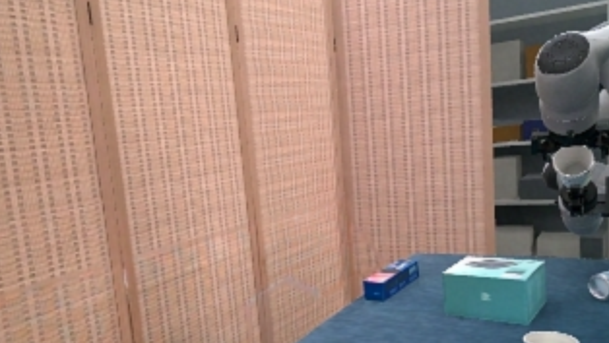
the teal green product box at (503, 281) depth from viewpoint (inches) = 44
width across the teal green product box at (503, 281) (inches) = 8
